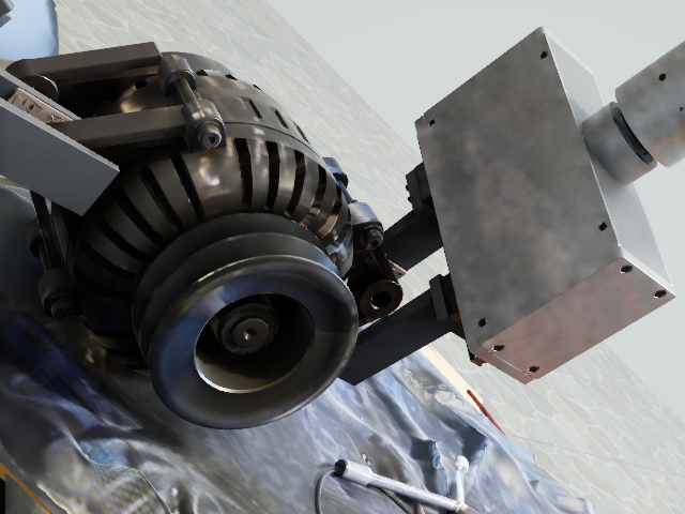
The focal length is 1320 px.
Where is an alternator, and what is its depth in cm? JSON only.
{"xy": [246, 297], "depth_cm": 56.2}
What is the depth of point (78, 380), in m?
0.57
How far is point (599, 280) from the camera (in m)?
0.55
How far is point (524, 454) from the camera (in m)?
0.93
